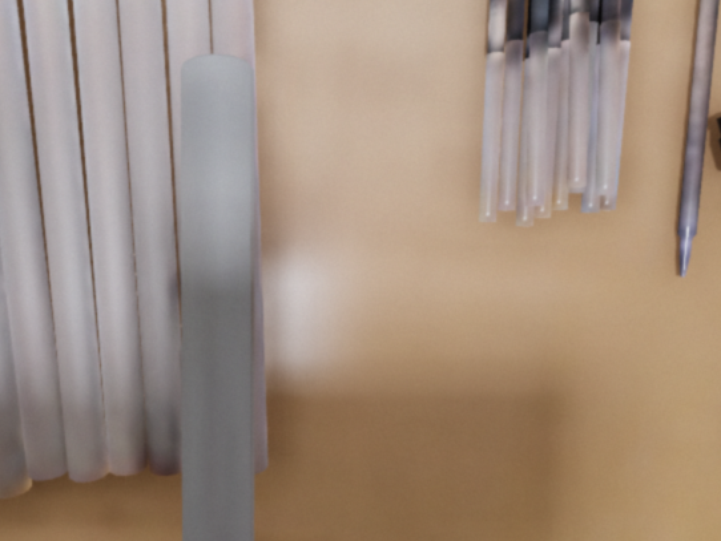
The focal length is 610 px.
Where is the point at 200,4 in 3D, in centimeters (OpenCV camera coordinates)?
(-3.4, -5.6, 12.6)

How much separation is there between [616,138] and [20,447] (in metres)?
0.149

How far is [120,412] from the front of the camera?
126 mm

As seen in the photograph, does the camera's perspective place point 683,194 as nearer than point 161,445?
No

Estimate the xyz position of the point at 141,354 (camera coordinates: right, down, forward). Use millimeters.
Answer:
(-49, 19, 130)

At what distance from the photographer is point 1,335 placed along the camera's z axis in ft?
0.402

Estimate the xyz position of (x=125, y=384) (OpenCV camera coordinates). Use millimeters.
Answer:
(-52, 25, 126)

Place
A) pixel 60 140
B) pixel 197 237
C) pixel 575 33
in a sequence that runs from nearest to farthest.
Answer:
pixel 197 237 < pixel 60 140 < pixel 575 33

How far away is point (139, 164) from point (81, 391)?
51 mm

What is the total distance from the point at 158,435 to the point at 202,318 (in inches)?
2.77

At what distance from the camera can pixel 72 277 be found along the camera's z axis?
0.404 ft

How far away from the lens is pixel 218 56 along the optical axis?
7.1 cm

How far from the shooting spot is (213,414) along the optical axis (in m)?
0.070

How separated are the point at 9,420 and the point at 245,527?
0.268 feet

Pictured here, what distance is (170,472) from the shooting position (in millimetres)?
129

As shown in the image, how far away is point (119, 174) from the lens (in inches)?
4.92

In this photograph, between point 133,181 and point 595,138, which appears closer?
point 133,181

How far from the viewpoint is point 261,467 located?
13.3 centimetres

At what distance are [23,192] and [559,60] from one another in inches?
4.74

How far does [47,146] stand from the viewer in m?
0.121

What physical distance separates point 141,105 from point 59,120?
0.058 ft

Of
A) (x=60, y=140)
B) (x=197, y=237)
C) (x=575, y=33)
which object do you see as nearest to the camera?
(x=197, y=237)
